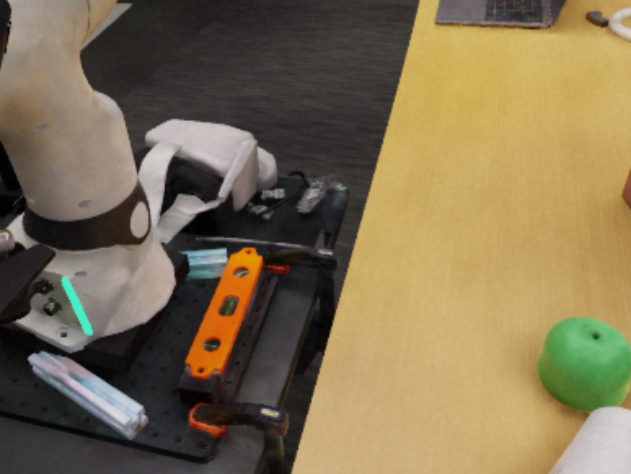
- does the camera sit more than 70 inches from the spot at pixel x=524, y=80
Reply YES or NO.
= NO
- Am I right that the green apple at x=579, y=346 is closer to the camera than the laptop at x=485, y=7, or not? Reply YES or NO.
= YES
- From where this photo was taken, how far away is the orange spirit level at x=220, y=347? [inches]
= 27.7
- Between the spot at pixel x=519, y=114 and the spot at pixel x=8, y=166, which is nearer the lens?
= spot at pixel x=8, y=166
